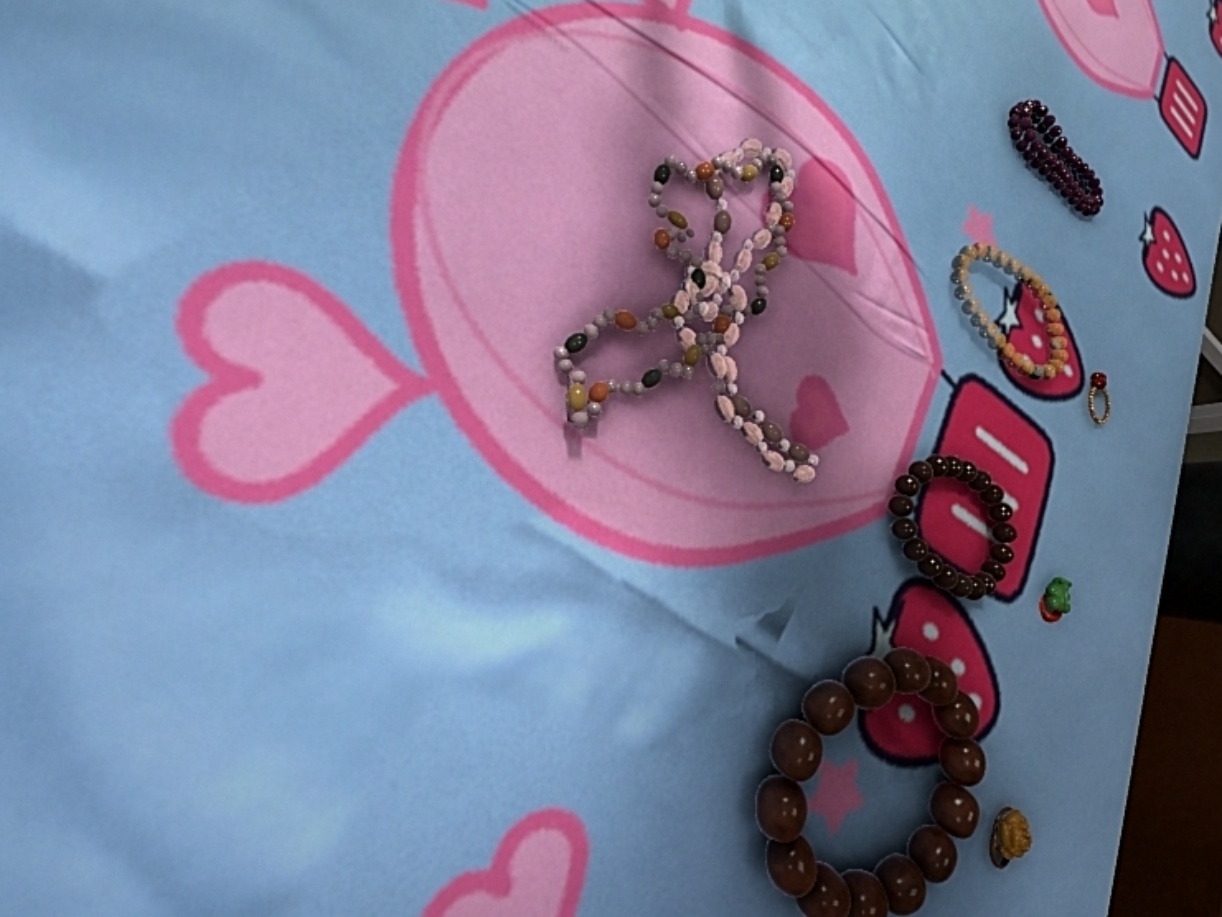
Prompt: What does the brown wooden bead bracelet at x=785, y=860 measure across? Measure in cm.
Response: 10.0cm.

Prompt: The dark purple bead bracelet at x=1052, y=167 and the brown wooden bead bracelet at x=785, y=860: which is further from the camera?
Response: The dark purple bead bracelet.

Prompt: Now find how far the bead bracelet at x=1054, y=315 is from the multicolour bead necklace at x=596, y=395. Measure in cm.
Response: 24.6cm.

